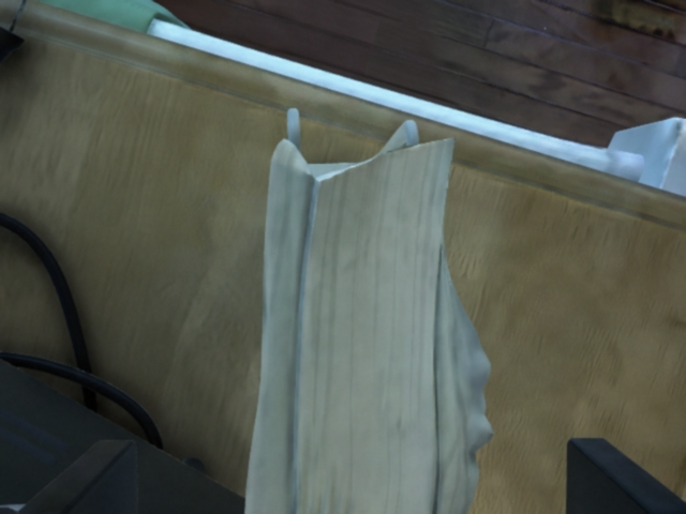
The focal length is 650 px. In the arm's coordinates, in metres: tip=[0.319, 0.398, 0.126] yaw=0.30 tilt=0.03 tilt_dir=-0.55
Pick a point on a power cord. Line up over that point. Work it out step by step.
Power cord: at (30, 361)
Going straight down, the gripper lands at: (339, 330)
Offset right in the picture: about -0.138 m
Offset up in the picture: about -0.011 m
Picture right, in the arm's axes = (cos(yaw), sin(yaw)) = (cos(0.30), sin(0.30)) = (0.955, 0.296)
Picture up, in the arm's axes = (-sin(yaw), cos(yaw)) = (-0.296, 0.955)
Move = offset right * picture right + offset up * picture up = -0.138 * (0.955, 0.296) + (-0.011) * (-0.296, 0.955) = (-0.129, -0.051) m
Target = tip + move = (0.319, 0.398) + (-0.129, -0.051) = (0.190, 0.347) m
Length of the move = sqrt((-0.129)^2 + (-0.051)^2) = 0.139 m
Already lined up (within 0.02 m)? 0.139 >= 0.02, so no
